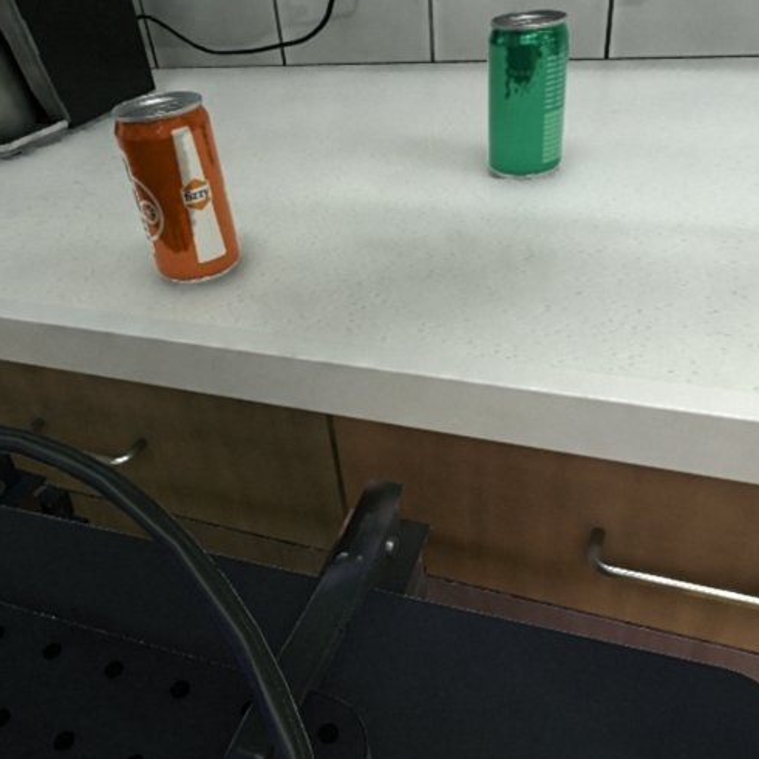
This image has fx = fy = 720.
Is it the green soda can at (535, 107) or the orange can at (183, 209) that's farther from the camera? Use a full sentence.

Looking at the green soda can at (535, 107) and the orange can at (183, 209), the one further back is the green soda can.

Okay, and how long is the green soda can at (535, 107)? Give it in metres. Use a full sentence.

The estimate for the length of the green soda can at (535, 107) is 0.117 m.

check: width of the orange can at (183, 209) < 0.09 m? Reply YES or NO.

YES

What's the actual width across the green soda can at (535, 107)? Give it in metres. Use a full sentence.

To fit around the green soda can at (535, 107), the fingers should spread 0.056 m.

